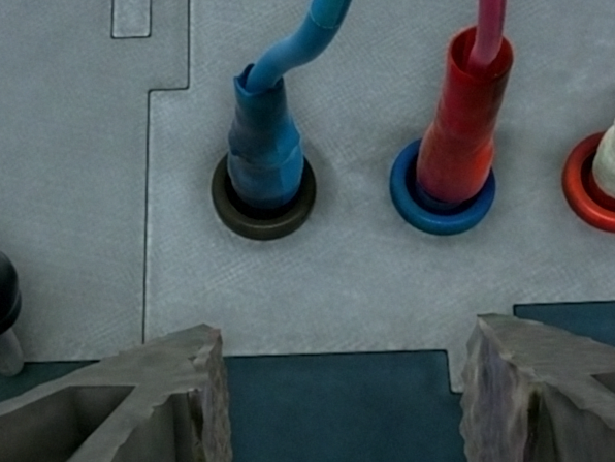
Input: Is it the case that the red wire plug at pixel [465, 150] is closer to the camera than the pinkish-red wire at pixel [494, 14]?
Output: No
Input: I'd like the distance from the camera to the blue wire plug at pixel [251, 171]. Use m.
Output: 0.128 meters
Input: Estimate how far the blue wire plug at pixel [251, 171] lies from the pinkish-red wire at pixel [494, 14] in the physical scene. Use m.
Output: 0.043 meters
